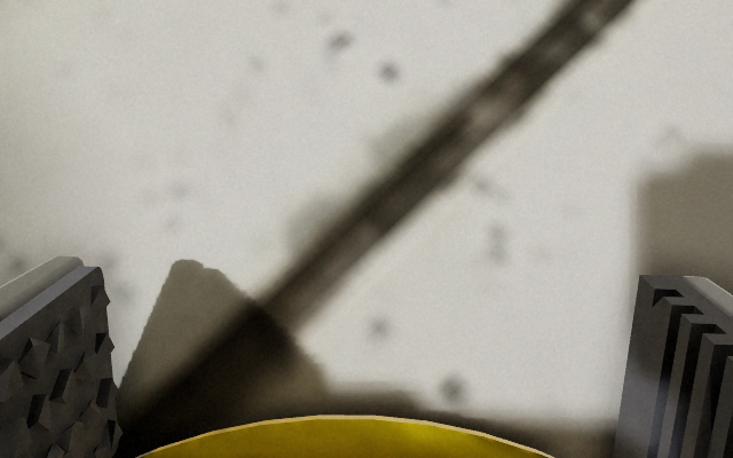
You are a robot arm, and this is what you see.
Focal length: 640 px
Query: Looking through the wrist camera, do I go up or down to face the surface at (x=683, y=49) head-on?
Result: Up.
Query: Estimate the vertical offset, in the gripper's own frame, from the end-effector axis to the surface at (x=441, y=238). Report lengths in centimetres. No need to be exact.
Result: Up by 1 centimeter.
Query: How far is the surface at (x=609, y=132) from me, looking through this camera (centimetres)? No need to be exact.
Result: 9 centimeters.
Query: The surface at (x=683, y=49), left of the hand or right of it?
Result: Right.
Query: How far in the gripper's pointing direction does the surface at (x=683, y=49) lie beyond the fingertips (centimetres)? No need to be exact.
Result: 4 centimeters.
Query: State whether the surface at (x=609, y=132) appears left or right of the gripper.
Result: Right.
